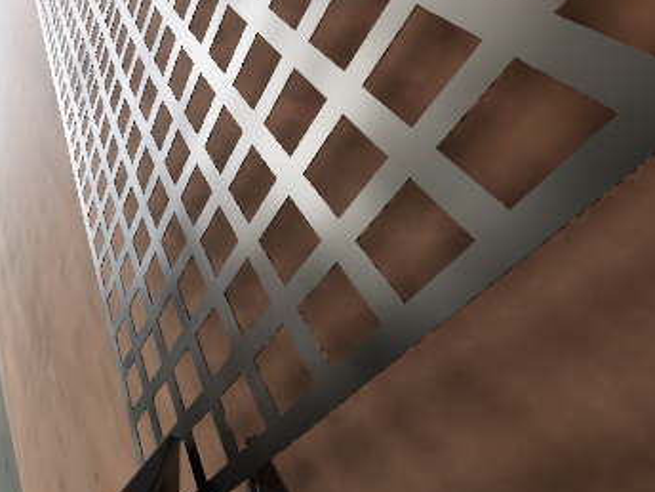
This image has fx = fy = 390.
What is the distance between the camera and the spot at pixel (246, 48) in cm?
roughly 7 cm

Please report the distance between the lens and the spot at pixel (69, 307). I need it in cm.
roughly 18 cm

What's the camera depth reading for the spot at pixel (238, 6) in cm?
roughly 7 cm

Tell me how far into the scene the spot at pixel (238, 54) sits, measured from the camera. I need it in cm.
roughly 7 cm

